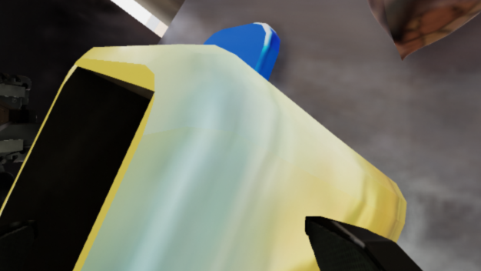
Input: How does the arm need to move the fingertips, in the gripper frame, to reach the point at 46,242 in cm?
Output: left 8.2 cm; down 6.1 cm; forward 7.4 cm
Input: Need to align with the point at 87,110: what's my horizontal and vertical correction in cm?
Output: left 5.8 cm; up 1.5 cm
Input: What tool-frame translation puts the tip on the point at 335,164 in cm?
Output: right 5.4 cm; up 1.6 cm; forward 1.1 cm
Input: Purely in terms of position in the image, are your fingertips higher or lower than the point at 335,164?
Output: lower
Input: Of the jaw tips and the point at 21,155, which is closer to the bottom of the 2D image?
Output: the jaw tips
